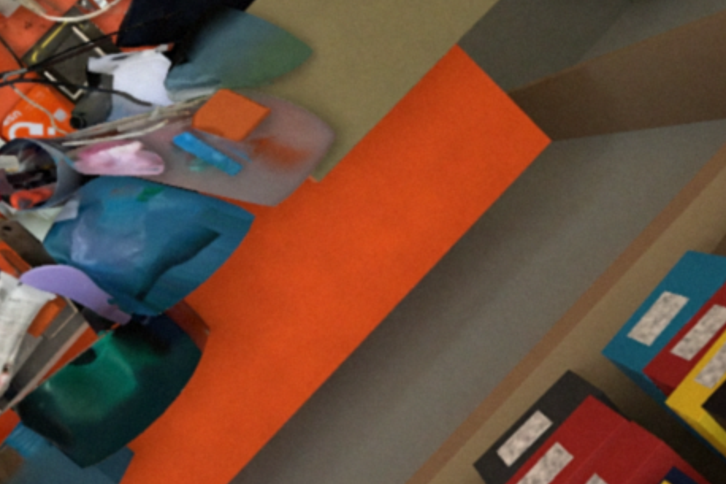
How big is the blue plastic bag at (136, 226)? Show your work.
Actual size ~ 19.0 cm
Edge pixels: (78, 190), (212, 275)
Size in the image = sqrt((212 - 78)**2 + (275 - 190)**2) = 159 px
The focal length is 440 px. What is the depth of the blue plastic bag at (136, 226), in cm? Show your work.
Depth = focal length * actual size / size in the image = 440 * 19.0 / 159 = 52.6 cm
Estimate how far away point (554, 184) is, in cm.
95.3
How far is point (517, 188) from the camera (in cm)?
107.8
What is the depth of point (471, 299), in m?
0.872
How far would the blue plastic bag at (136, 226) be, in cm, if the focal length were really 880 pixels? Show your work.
Depth = focal length * actual size / size in the image = 880 * 19.0 / 159 = 105.2 cm
